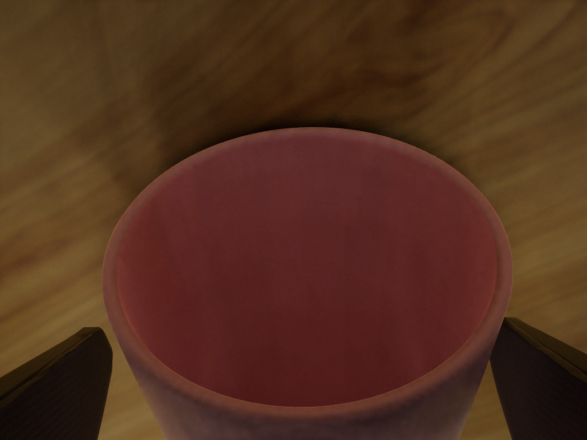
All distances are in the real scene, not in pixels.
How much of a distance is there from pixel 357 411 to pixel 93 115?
0.099 meters

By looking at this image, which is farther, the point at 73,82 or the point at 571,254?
the point at 571,254

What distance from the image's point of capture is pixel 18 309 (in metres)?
0.198

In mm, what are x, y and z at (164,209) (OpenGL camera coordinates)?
(-29, 2, -151)

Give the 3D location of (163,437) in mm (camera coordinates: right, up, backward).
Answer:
(-45, -75, -233)

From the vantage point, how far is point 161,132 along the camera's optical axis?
0.165 meters

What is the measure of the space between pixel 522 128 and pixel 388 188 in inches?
1.44

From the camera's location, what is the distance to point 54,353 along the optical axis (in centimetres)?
12.7

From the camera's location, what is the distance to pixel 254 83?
0.518ft

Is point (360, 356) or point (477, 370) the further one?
point (360, 356)

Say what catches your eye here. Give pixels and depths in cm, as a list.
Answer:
- pink cup (253, 246): 17.7 cm

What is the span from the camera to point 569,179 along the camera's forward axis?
0.174 m

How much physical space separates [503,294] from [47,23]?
0.112 metres

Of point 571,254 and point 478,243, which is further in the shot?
point 571,254

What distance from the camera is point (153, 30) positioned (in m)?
0.150

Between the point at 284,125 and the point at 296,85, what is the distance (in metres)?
0.011

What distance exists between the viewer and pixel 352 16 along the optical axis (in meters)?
0.149

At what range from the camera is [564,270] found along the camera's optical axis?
0.191 meters
